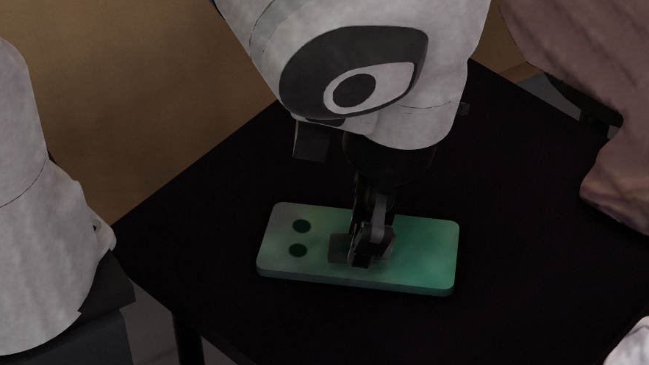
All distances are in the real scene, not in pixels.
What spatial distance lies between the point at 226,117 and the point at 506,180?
1.794ft

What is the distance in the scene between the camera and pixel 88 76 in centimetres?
160.1

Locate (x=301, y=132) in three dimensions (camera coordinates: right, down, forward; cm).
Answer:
(-1.7, -3.8, 106.1)

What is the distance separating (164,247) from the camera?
126.5 centimetres

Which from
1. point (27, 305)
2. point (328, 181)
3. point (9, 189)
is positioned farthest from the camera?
point (328, 181)

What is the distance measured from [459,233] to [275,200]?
176mm

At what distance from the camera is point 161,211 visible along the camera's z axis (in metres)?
1.29

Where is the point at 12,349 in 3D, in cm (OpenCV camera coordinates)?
(-23.5, 12.6, 104.5)

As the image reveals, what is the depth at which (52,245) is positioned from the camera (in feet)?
3.36

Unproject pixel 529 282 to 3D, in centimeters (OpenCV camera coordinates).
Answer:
(18.2, 8.9, 123.0)

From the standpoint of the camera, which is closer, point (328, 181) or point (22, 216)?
point (22, 216)

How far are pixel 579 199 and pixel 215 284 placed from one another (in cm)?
34.9

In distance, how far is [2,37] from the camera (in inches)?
59.11

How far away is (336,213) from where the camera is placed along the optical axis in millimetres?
1273

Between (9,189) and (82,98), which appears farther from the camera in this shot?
(82,98)

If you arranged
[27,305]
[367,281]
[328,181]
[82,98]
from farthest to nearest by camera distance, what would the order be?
[82,98], [328,181], [367,281], [27,305]

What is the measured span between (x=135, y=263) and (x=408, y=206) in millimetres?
257

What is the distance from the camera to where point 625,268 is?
1.24 meters

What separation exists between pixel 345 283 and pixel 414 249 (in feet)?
0.23

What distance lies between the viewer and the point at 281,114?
1.38m

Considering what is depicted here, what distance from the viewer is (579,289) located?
1.22 metres

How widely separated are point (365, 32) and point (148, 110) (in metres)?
0.79

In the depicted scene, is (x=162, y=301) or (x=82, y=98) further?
(x=82, y=98)
